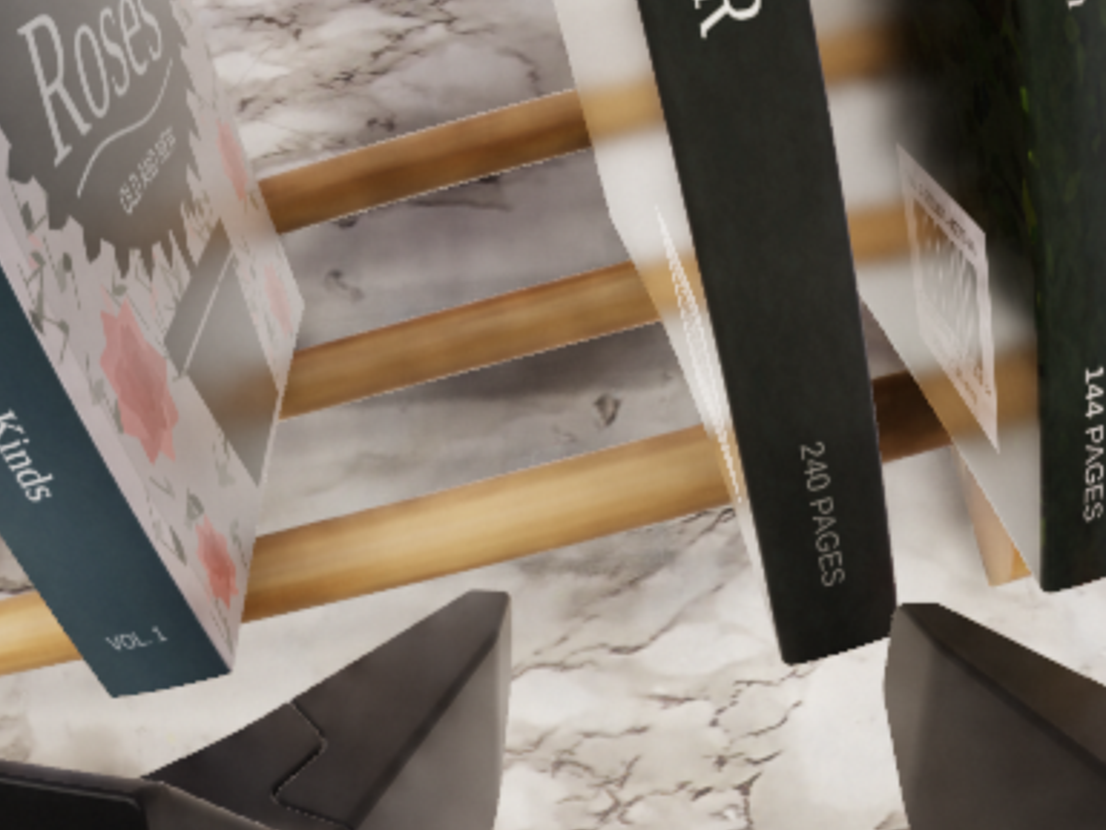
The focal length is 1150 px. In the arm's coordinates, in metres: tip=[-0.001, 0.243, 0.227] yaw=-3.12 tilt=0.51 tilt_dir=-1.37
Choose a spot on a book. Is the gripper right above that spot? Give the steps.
Book: pixel (87, 257)
Where the gripper would land: (701, 649)
Offset right in the picture ≈ -0.090 m
Offset up in the picture ≈ 0.050 m
Picture right, in the arm's axes = (cos(yaw), sin(yaw)) = (cos(-3.12), sin(-3.12)) = (-1.000, -0.022)
Picture up, in the arm's axes = (-sin(yaw), cos(yaw)) = (0.022, -1.000)
Move = offset right * picture right + offset up * picture up = -0.090 * (-1.000, -0.022) + 0.050 * (0.022, -1.000) = (0.091, -0.048) m
New position = tip + move = (-0.001, 0.243) + (0.091, -0.048) = (0.090, 0.195) m
Distance to move = sqrt(0.091^2 + (-0.048)^2) = 0.103 m
Lined up (within 0.02 m)? 0.103 >= 0.02, so no
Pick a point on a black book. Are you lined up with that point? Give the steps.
Black book: pixel (679, 27)
Where the gripper would land: (701, 649)
Offset right in the picture ≈ -0.004 m
Offset up in the picture ≈ 0.054 m
Picture right, in the arm's axes = (cos(yaw), sin(yaw)) = (cos(-3.12), sin(-3.12)) = (-1.000, -0.022)
Picture up, in the arm's axes = (-sin(yaw), cos(yaw)) = (0.022, -1.000)
Move = offset right * picture right + offset up * picture up = -0.004 * (-1.000, -0.022) + 0.054 * (0.022, -1.000) = (0.005, -0.054) m
New position = tip + move = (-0.001, 0.243) + (0.005, -0.054) = (0.004, 0.189) m
Distance to move = sqrt(0.005^2 + (-0.054)^2) = 0.054 m
Lined up (within 0.02 m)? 0.054 >= 0.02, so no
